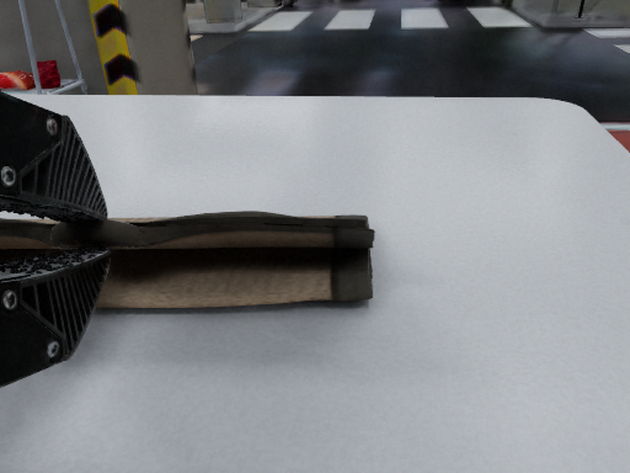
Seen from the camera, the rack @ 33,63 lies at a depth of 181 centimeters.
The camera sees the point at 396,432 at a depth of 16 centimeters.
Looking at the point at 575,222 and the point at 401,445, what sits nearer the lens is the point at 401,445.
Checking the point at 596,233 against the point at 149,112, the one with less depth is the point at 596,233.
